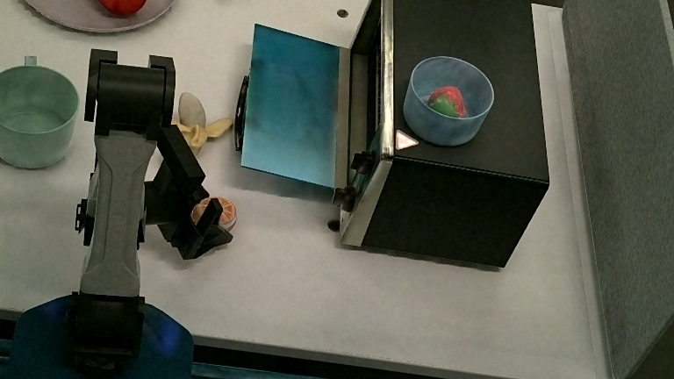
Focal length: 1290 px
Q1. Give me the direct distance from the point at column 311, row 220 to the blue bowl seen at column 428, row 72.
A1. It's about 0.28m.

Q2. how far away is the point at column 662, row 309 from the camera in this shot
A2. Maybe 1.63m.

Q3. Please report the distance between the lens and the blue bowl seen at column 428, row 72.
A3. Roughly 1.71m.

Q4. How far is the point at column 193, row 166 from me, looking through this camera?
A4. Roughly 1.60m from the viewpoint.

